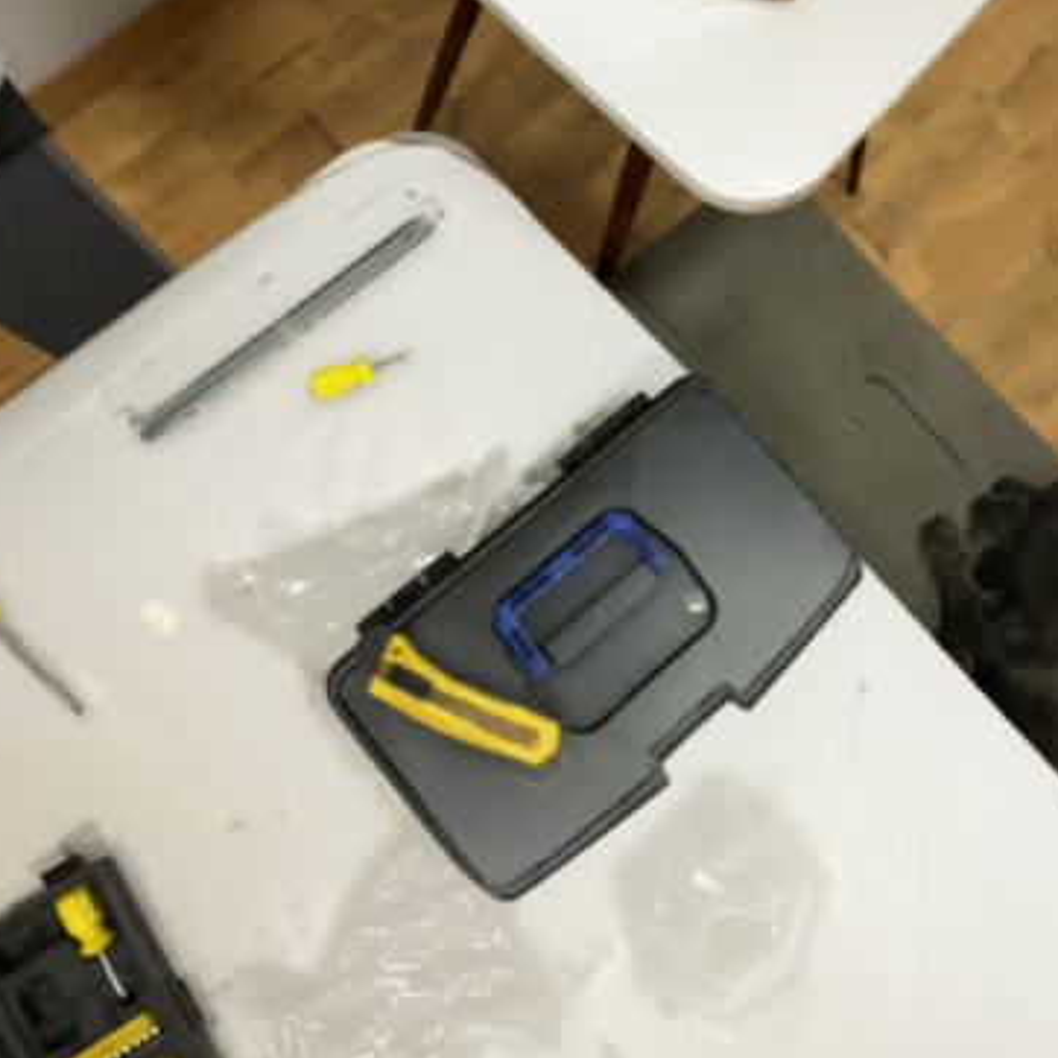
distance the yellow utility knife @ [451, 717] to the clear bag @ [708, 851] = 24.6 cm.
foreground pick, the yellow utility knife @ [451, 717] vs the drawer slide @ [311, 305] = The yellow utility knife.
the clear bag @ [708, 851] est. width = 17.7 cm.
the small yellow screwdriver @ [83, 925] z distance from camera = 62.3 cm.
